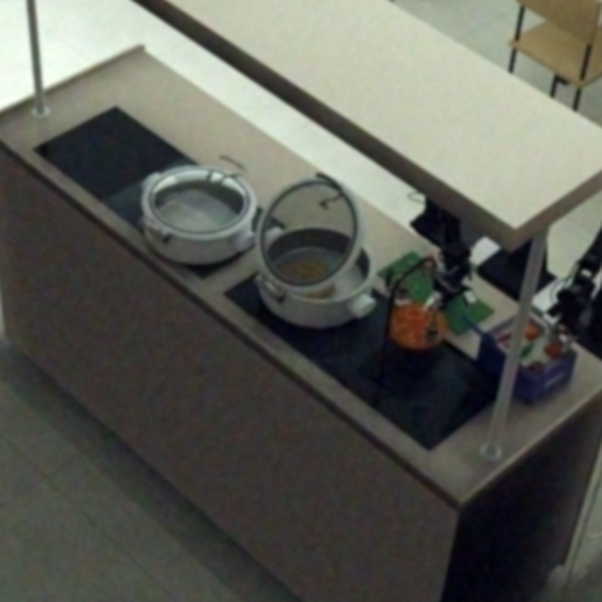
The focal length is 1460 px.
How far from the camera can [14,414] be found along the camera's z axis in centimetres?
506.6

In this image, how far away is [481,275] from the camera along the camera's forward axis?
4446mm

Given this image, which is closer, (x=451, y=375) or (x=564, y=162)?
(x=564, y=162)

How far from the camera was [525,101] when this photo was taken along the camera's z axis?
10.856ft

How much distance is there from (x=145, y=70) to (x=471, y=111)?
1926 mm

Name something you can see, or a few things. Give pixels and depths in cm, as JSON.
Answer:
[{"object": "silver pot", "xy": [200, 200], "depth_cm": 425.6}, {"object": "black stand", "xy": [404, 366], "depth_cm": 400.3}]

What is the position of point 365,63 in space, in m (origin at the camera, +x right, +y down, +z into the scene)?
(0.148, -0.547, 3.379)

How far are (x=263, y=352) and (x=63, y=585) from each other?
1.13m

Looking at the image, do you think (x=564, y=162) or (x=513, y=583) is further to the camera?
(x=513, y=583)

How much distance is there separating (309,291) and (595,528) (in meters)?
1.51

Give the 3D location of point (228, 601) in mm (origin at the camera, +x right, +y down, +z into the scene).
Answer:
(-228, 942, 4563)

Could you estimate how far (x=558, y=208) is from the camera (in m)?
3.09

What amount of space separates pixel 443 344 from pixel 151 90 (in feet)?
4.72

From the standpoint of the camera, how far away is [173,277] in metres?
4.19

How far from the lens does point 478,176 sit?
3107 mm

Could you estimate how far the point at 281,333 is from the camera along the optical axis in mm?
4082

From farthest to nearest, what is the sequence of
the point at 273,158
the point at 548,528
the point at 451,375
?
the point at 273,158 → the point at 548,528 → the point at 451,375

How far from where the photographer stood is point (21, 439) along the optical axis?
4.99 m
